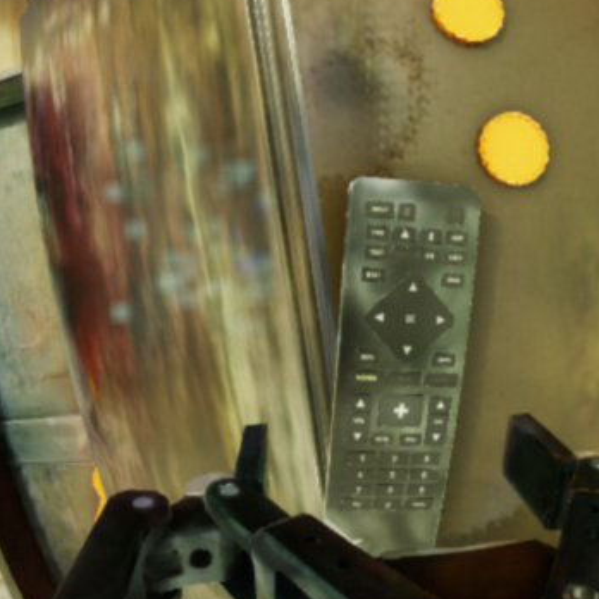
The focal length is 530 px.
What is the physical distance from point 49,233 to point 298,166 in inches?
12.40

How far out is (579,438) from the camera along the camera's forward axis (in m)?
0.241

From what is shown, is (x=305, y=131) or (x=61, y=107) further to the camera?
(x=61, y=107)

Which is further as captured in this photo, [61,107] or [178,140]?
[61,107]

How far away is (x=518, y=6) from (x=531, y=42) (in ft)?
0.060

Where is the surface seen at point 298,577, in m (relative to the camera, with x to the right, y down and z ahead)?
(0.000, 0.046, 0.080)

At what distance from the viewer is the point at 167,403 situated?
340 millimetres

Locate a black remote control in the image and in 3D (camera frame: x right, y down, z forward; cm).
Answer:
[424,253], at (4.7, -1.7, 19.8)

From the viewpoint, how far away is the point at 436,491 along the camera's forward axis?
8.45 inches

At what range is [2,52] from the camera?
1.174 metres

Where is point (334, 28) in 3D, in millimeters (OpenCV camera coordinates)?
(15, -115, 207)

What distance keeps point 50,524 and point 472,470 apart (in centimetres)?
64.5

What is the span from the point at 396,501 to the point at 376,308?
3.33 inches

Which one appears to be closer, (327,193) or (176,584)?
(176,584)

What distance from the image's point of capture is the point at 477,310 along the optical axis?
229mm

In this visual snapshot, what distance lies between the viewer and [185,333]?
30.2 cm

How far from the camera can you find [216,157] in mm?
246

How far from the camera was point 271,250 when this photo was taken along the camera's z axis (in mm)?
232
